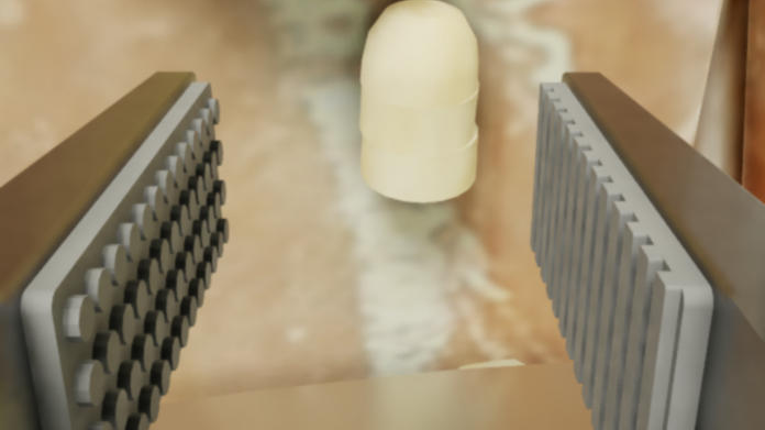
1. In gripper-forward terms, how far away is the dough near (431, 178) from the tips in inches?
2.7 in
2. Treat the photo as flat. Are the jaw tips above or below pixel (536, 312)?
above
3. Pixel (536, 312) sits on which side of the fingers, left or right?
right
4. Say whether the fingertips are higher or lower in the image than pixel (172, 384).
higher
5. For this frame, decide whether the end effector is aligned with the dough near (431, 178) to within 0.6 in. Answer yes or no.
no
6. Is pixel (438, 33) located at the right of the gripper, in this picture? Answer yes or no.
yes
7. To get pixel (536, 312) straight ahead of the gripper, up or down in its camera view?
down
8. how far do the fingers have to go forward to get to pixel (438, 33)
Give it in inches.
2.6 in
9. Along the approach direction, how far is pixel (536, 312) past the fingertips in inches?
4.2 in
